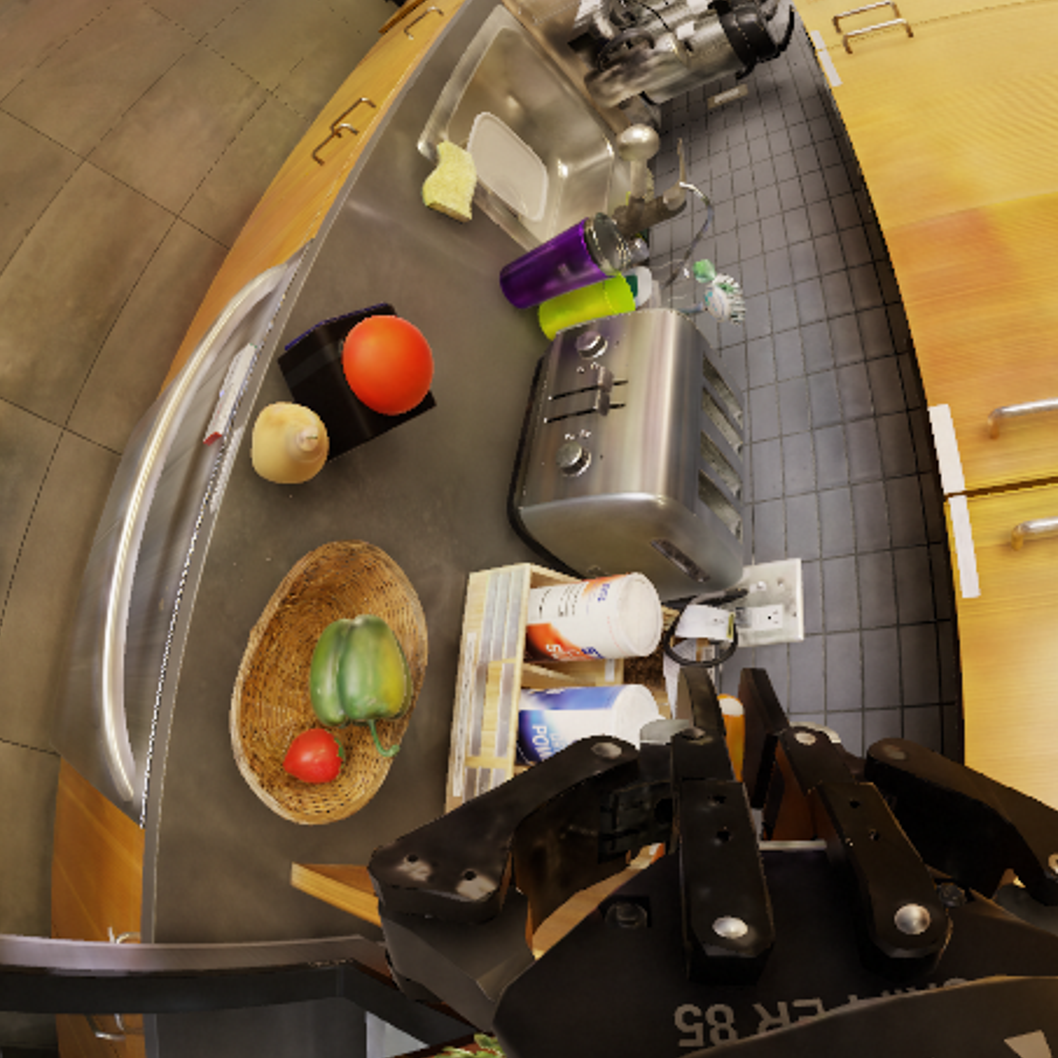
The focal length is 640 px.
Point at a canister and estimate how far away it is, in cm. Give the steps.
Pixel: (582, 610)
Edge pixels: (527, 622), (660, 613)
Size in the image = sqrt((660 - 527)**2 + (622 - 613)**2) = 133 px
True size ~ 12.7 cm
Depth = focal length * true size / size in the image = 640 * 12.7 / 133 = 61.1 cm
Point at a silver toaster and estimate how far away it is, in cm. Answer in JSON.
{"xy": [601, 407], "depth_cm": 67.3}
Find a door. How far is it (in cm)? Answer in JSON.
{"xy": [1033, 127], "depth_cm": 45.7}
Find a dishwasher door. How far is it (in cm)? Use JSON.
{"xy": [157, 564], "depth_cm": 49.9}
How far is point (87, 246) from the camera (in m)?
0.901
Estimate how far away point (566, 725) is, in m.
0.541
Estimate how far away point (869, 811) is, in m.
0.092
